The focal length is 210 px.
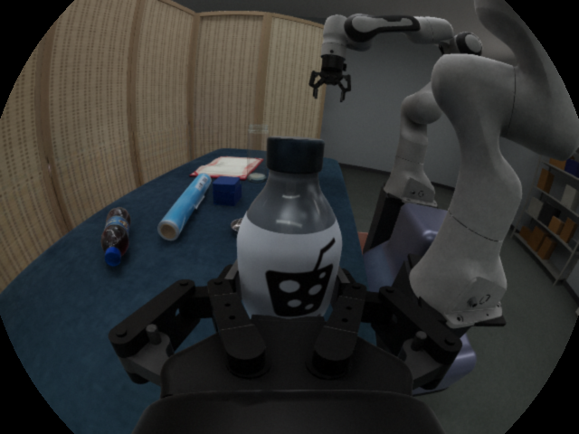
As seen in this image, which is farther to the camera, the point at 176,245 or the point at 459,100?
the point at 176,245

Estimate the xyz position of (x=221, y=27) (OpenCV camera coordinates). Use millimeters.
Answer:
(-452, -1255, 941)

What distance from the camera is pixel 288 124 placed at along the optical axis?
1.420 m

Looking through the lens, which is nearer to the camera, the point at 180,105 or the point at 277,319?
the point at 277,319

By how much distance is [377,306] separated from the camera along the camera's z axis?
9.8cm

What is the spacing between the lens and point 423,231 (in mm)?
446

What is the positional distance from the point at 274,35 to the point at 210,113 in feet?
2.308

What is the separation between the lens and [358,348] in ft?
0.202

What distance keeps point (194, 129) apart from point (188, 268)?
128.3cm

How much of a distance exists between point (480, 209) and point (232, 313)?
0.979 feet

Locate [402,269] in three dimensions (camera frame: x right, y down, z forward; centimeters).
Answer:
(22.9, 10.8, 37.7)

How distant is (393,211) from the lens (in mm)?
697

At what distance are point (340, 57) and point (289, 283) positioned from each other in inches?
29.51

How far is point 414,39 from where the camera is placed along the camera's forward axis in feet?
1.431

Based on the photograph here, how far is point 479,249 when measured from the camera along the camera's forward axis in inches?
8.00

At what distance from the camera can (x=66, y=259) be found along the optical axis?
253 millimetres

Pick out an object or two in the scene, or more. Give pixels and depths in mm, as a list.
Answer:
- bright blue long roll [175, 221]: 357 mm
- dark cola bottle [112, 233]: 275 mm
- clear cylindrical container [257, 154]: 630 mm
- blue block [224, 185]: 495 mm

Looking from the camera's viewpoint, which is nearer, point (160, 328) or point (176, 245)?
point (160, 328)
